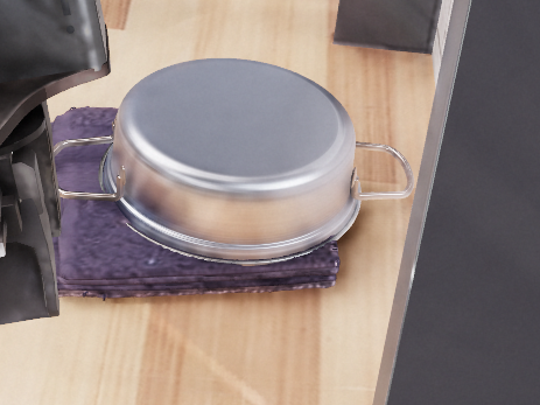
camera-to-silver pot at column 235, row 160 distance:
519 mm
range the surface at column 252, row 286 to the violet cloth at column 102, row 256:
54 mm
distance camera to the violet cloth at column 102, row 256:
515 mm
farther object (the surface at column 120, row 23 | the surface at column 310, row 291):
The surface at column 120, row 23
